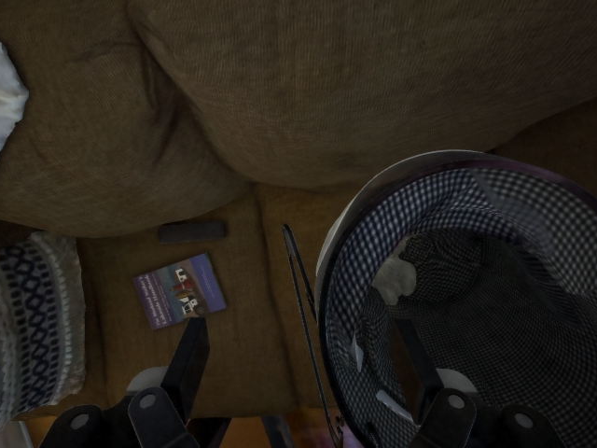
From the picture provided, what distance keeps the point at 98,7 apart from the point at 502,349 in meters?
0.765

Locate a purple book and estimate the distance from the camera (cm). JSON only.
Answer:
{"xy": [181, 279], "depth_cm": 83.1}

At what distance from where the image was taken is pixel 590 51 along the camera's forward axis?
34.9 centimetres

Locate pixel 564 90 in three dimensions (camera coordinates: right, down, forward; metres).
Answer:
(0.323, -0.163, 0.392)

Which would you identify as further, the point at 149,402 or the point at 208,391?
the point at 208,391

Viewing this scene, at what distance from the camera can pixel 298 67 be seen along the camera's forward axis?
1.170ft

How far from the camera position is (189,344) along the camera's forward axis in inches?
5.02

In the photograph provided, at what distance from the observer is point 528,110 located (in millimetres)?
421

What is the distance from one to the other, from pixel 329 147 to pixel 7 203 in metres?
0.546

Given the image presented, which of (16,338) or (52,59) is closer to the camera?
(52,59)

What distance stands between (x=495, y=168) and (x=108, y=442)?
336 mm

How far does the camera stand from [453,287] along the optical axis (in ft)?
2.358

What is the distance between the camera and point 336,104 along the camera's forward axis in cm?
39.0

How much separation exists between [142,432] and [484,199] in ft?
1.113

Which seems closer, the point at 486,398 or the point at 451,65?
the point at 451,65

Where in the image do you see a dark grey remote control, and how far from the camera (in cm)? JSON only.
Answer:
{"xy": [180, 231], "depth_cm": 80.3}

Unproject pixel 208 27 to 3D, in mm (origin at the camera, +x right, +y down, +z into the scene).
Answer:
(-98, -212, 342)

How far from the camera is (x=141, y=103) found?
1.342 ft

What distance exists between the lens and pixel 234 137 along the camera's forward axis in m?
0.471
